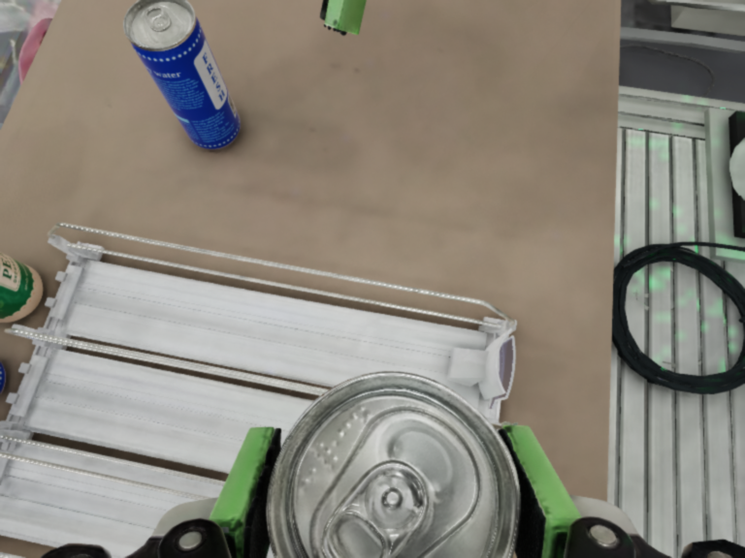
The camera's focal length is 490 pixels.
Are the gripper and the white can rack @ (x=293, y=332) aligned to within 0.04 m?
no
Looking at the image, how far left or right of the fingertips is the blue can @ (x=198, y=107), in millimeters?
left 149 mm
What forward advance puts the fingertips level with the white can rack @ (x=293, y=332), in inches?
about 10.0 in
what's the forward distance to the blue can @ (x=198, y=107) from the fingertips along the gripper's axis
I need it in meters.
about 0.301 m
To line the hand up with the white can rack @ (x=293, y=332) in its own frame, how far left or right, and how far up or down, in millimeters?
left 70 mm, then down 61 mm
